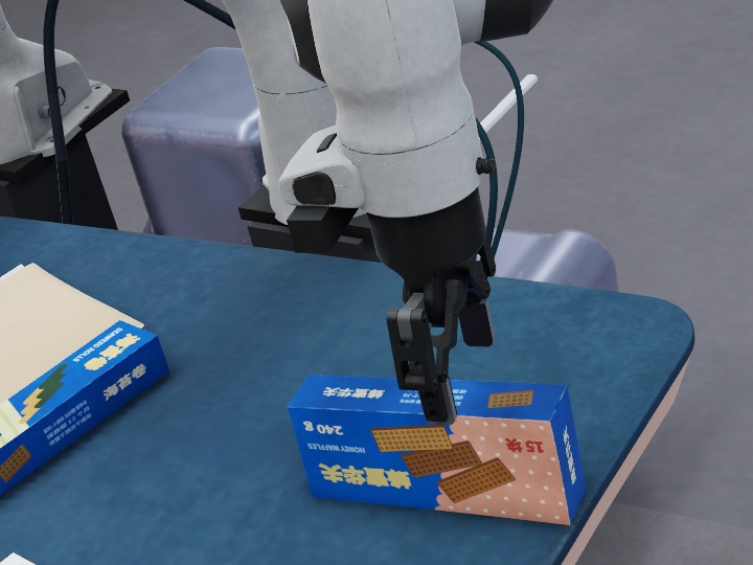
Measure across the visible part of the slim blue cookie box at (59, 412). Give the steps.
True span ≈ 6.8 cm
Edge pixels: (35, 378), (77, 438)
Apparent span = √((77 - 35)² + (438 - 378)²) = 73 px
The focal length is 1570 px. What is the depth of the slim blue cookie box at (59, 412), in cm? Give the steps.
Depth = focal length · true span / apparent span = 1570 · 6.8 / 73 = 146.2 cm
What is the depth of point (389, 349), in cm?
138.2
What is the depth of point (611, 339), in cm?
132.6
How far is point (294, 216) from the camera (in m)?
1.028
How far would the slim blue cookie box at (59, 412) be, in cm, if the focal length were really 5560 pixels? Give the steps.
Depth = focal length · true span / apparent span = 5560 · 6.8 / 73 = 517.9 cm
